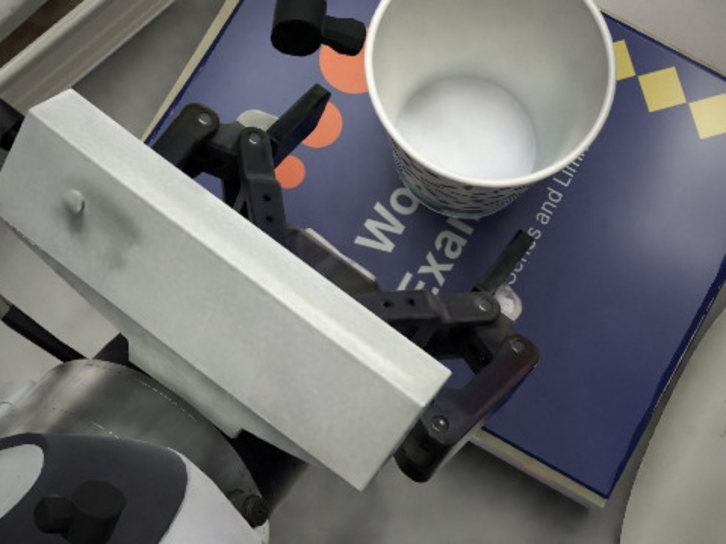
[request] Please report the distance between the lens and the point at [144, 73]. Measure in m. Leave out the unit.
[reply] 0.73
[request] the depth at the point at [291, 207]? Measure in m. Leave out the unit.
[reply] 0.67
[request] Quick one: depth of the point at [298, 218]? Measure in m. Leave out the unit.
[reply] 0.67
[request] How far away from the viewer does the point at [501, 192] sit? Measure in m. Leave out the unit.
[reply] 0.59
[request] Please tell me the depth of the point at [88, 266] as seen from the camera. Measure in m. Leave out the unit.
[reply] 0.44
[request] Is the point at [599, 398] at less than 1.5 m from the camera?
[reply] Yes.
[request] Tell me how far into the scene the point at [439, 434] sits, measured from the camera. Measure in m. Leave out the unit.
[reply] 0.52
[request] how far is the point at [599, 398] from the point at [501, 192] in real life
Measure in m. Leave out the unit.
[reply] 0.11
